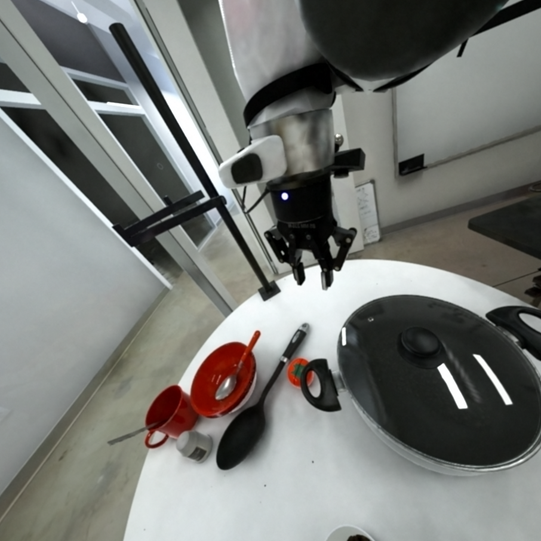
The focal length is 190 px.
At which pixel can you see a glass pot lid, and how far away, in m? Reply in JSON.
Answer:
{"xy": [408, 393], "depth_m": 0.239}

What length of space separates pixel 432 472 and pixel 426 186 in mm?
1993

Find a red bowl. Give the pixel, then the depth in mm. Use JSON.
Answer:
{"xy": [207, 405], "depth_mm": 454}

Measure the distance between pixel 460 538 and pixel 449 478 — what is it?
5.2cm

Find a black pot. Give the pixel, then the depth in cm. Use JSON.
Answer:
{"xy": [515, 324], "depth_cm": 25.5}

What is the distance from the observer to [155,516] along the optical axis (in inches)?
15.11

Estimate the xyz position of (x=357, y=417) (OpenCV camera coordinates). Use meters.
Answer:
(0.168, 0.275, 0.351)

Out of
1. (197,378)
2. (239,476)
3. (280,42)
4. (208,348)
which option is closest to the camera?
(280,42)

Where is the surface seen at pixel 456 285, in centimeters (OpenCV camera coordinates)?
(48.4, 3.7, 44.6)

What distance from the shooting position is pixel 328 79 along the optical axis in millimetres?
147

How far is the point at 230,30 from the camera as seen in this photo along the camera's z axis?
14.4 cm

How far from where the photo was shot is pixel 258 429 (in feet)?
1.34

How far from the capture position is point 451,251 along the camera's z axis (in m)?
1.36

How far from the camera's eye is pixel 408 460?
0.938ft

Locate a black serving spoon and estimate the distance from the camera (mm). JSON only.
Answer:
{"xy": [252, 430], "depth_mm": 413}

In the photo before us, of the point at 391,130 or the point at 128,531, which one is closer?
the point at 128,531

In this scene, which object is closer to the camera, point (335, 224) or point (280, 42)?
point (280, 42)

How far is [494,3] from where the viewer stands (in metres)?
0.06

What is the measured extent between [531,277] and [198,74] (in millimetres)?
2363

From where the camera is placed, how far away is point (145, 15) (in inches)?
42.17

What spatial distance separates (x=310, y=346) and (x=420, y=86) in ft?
6.03
